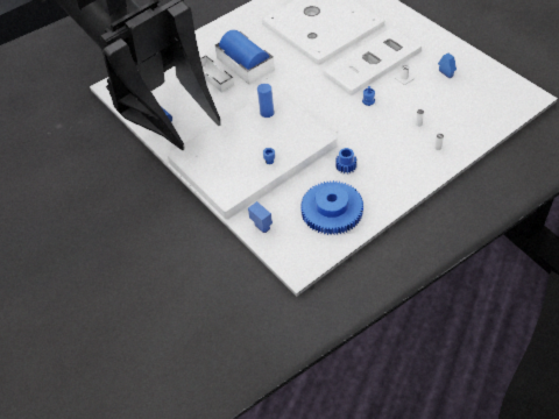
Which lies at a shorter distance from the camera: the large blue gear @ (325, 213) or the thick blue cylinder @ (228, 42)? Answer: The large blue gear
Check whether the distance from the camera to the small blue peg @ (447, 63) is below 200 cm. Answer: Yep
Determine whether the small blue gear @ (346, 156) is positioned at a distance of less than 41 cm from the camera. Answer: Nope
